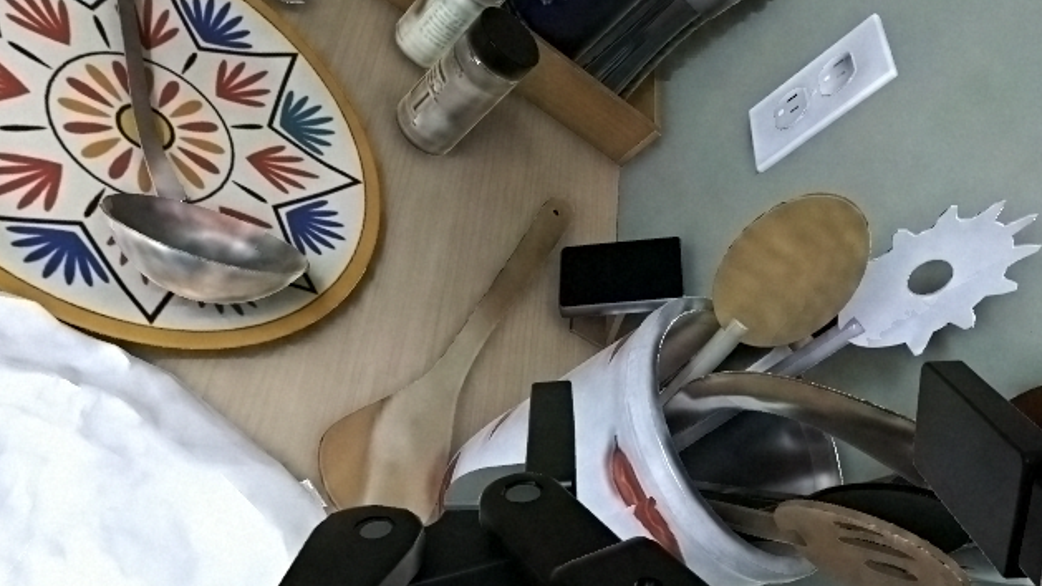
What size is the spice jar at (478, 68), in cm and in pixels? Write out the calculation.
Real size ≈ 11.2 cm
Endpoints: (406, 140), (523, 24)
Apparent size = √((523 − 406)² + (140 − 24)²) = 165 px
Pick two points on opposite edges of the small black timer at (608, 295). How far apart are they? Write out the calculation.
Real size ≈ 9.0 cm
Endpoints: (558, 300), (685, 289)
Apparent size = √((685 − 558)² + (300 − 289)²) = 127 px
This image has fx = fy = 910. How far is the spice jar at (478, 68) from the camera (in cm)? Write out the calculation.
Distance = focal length × real size ÷ apparent size = 910 × 11.2 ÷ 165 = 61.8 cm
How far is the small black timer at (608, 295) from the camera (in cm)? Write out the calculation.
Distance = focal length × real size ÷ apparent size = 910 × 9.0 ÷ 127 = 64.5 cm
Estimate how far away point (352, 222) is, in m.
0.539
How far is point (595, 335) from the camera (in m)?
0.666
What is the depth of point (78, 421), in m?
0.361
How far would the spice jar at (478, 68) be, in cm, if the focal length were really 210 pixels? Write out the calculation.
Distance = focal length × real size ÷ apparent size = 210 × 11.2 ÷ 165 = 14.3 cm
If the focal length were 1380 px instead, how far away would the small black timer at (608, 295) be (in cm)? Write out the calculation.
Distance = focal length × real size ÷ apparent size = 1380 × 9.0 ÷ 127 = 97.8 cm
